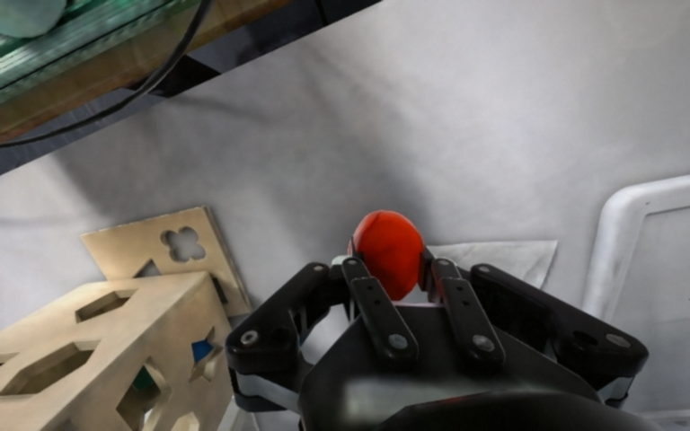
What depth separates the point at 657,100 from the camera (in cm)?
18.7

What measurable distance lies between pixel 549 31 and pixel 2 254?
55.5 cm

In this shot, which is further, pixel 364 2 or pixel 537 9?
pixel 364 2

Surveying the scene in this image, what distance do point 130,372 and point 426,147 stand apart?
27.5 centimetres

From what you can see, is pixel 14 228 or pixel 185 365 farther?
pixel 14 228

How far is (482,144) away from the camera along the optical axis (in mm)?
199

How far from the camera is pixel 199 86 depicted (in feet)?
0.616

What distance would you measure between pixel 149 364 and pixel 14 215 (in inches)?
8.79

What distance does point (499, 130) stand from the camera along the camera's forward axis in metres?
0.195

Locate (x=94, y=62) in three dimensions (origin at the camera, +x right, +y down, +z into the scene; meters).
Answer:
(-0.326, -0.200, 0.294)

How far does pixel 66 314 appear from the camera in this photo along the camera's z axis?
193 millimetres

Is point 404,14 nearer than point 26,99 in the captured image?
Yes

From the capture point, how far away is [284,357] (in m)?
0.070

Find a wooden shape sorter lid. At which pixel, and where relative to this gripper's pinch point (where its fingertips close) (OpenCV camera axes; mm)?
(111,251), offset (-267, 12, 61)

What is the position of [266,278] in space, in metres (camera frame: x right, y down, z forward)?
(-0.085, 0.069, 0.244)

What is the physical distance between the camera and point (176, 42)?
0.287 m

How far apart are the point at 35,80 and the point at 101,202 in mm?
242

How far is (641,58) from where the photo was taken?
7.01 inches
